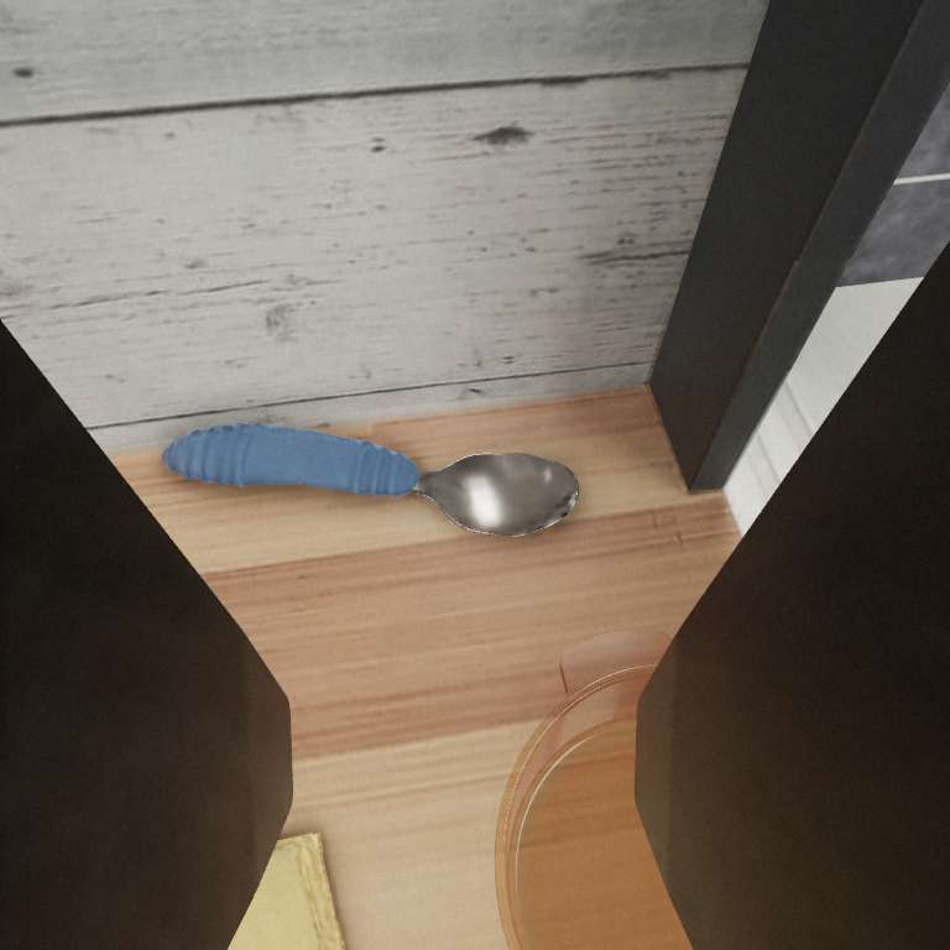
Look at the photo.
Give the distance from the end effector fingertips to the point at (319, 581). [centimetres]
16.2 centimetres

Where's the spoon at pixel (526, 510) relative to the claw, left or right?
right

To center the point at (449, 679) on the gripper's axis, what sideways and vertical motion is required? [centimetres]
left by 0.6 centimetres / down by 5.0 centimetres

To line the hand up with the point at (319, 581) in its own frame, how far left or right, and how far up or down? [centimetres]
left by 4.7 centimetres / down by 2.7 centimetres

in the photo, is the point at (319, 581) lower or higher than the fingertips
higher

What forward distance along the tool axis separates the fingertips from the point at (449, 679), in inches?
5.2 inches

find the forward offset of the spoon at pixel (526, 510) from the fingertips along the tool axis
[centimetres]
16.6 centimetres

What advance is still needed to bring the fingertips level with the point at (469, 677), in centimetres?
13.4 centimetres

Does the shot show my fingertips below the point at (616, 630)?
yes

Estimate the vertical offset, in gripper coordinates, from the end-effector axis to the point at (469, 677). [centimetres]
down by 5.0 centimetres

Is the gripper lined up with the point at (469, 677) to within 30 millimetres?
no

